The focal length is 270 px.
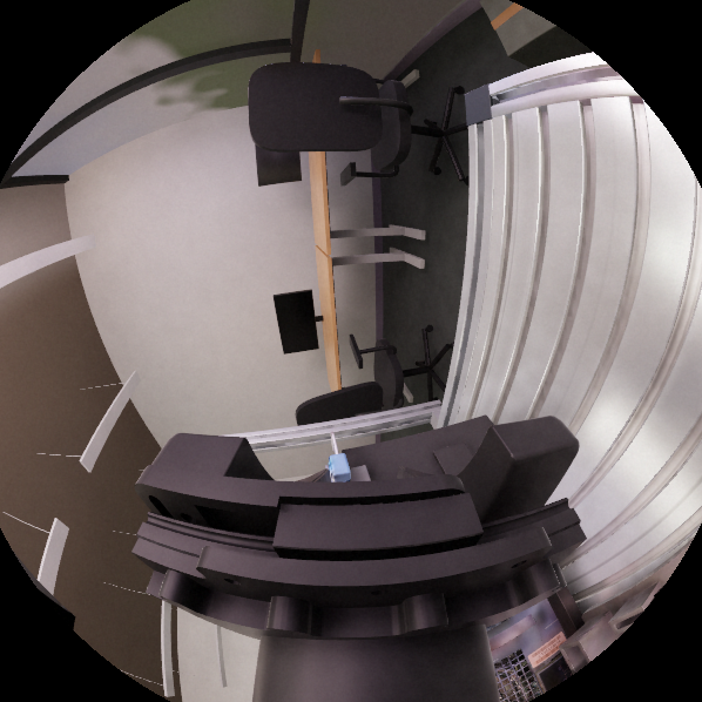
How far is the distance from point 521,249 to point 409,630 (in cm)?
23.7

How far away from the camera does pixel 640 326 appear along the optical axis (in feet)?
0.29

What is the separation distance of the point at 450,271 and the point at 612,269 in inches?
66.37

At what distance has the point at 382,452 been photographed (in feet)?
0.67

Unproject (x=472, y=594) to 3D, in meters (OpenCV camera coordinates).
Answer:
(0.020, 0.040, 0.028)

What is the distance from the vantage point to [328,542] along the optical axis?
29mm

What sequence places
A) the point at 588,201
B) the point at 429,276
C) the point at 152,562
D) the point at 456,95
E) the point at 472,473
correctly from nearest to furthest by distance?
the point at 152,562, the point at 472,473, the point at 588,201, the point at 456,95, the point at 429,276

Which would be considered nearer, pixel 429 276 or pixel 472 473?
pixel 472 473

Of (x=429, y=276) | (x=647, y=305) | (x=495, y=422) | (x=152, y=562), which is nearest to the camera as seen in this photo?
(x=152, y=562)

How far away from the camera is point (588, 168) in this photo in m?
0.10

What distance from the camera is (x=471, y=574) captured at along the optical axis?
23 mm

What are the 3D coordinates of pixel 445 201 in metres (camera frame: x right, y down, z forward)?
(0.611, -0.971, 1.481)

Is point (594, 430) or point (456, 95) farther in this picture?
point (456, 95)

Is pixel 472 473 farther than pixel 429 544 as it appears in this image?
Yes

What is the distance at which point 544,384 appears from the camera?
180 millimetres

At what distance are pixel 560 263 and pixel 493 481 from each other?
0.18 m

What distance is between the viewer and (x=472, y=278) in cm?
26.3

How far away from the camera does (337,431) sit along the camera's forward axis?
0.46 m

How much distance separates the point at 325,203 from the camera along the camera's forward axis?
1.49 m

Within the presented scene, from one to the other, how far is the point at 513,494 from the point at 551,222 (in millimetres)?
191

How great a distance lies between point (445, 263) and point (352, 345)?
2.757 ft

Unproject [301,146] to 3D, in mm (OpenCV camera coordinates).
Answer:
(-190, -789, 813)

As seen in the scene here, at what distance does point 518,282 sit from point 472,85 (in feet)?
5.22
